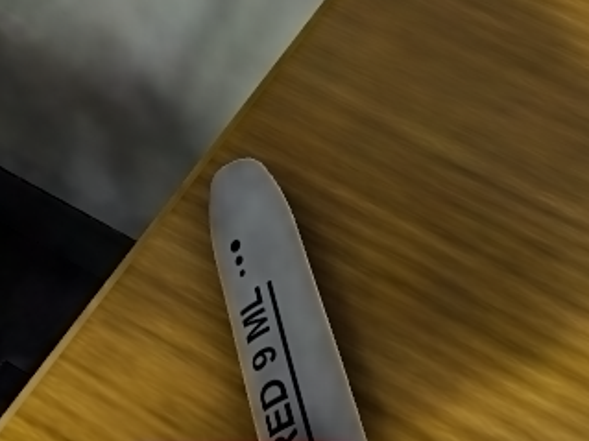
Which is the more distant of the marker pen at (250,255) and pixel (403,143)? -> pixel (403,143)
Need depth of pixel (575,357) from the camera. -> 22 centimetres
please estimate depth for pixel (176,135) -> 81 centimetres
How far does pixel (547,43) lie from the point of view of this shot? -> 26 centimetres
distance from camera to pixel (569,98)? -> 25 centimetres
Looking at this photo, what's the depth of pixel (338,23)? -> 26 centimetres
From where this photo was taken, how far away is pixel (309,196)? -> 23 centimetres
